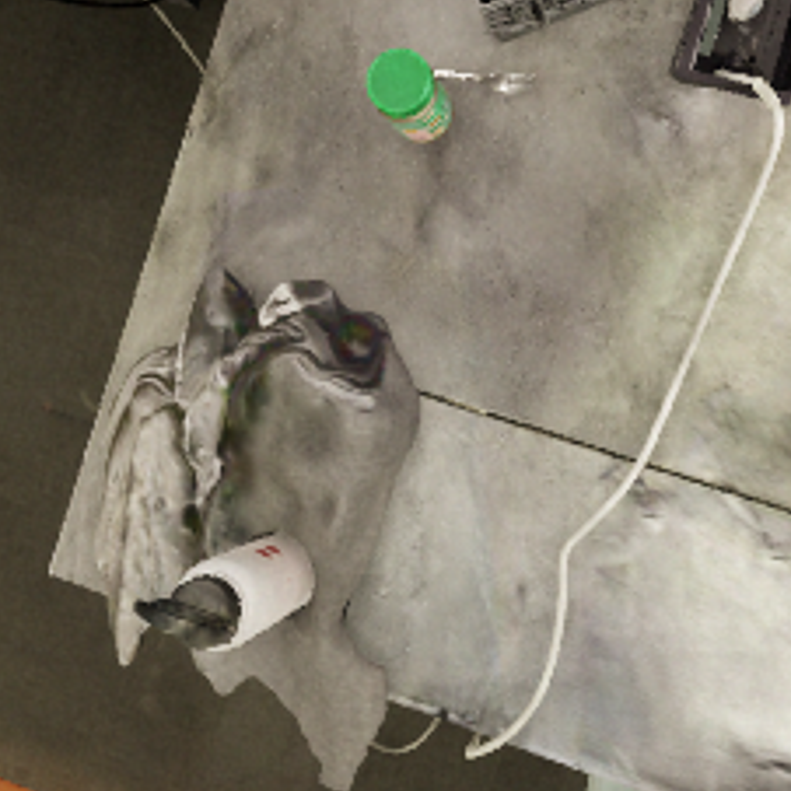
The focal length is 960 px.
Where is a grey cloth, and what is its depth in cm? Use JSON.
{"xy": [243, 383], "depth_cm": 109.2}
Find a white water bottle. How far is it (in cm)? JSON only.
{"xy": [274, 579], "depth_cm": 99.8}
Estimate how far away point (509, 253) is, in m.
1.132
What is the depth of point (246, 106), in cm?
118.0
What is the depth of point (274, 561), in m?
1.023
